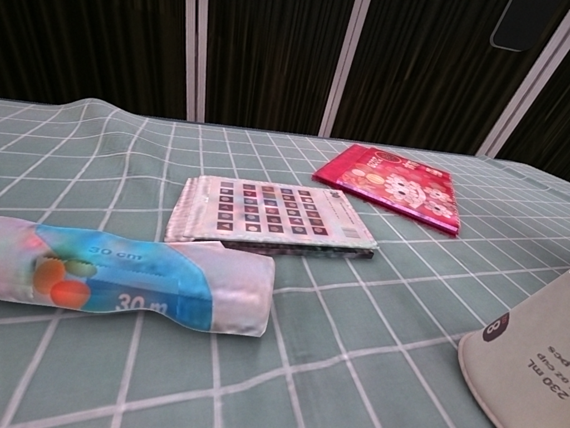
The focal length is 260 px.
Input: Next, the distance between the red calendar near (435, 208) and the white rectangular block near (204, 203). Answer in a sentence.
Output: The segment joining the red calendar near (435, 208) and the white rectangular block near (204, 203) has a length of 0.265 metres.
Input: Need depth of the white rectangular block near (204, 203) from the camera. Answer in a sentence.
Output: The range from the camera to the white rectangular block near (204, 203) is 0.218 metres.
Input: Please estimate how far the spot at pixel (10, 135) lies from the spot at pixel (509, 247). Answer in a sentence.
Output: The spot at pixel (10, 135) and the spot at pixel (509, 247) sit about 0.562 metres from each other.
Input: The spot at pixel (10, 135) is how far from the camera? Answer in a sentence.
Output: The range from the camera to the spot at pixel (10, 135) is 0.275 metres.
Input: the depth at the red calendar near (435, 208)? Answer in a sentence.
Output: The depth at the red calendar near (435, 208) is 0.308 metres.
